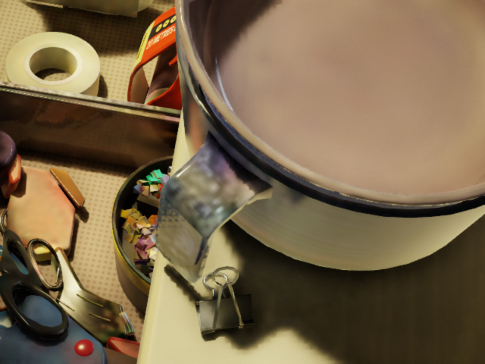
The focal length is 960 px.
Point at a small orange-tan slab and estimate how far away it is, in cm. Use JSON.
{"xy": [76, 196], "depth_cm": 50.5}
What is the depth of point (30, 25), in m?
0.576
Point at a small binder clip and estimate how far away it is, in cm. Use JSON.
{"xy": [211, 309], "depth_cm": 26.5}
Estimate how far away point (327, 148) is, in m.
0.275
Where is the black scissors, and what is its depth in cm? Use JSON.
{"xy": [9, 277], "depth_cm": 45.8}
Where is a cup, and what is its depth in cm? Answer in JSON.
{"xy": [217, 157], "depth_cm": 24.9}
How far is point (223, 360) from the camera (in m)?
0.265
